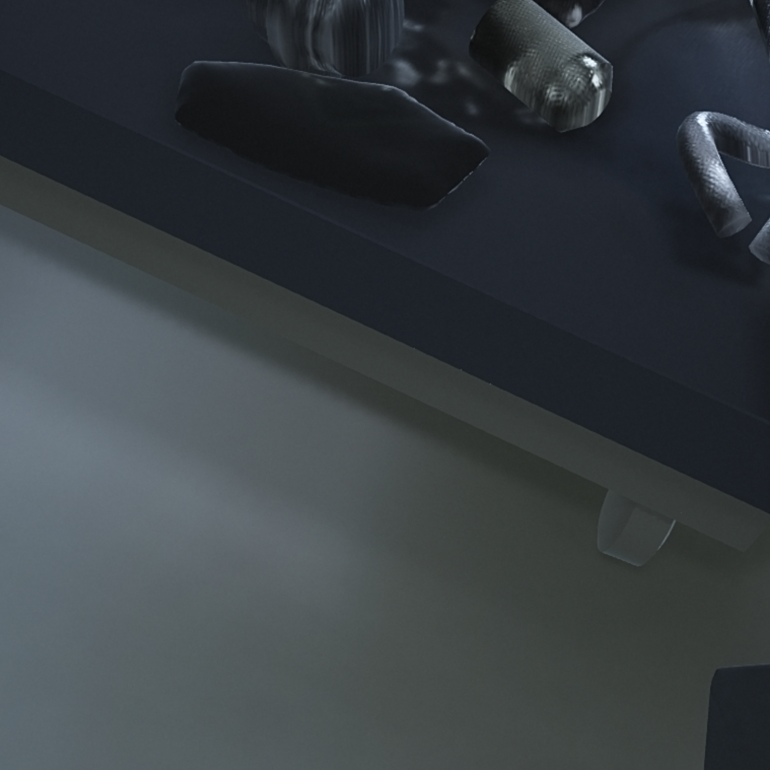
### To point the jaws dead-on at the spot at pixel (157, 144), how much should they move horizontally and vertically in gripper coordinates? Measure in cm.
left by 4.4 cm, up by 7.5 cm

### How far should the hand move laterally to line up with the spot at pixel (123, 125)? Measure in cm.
left by 5.7 cm

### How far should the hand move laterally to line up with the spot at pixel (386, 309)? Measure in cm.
right by 4.5 cm

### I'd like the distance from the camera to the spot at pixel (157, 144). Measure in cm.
47.1 cm

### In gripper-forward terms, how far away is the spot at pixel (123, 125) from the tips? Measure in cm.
39.8 cm

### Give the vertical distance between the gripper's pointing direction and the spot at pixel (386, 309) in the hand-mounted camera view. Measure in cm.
up by 1.2 cm

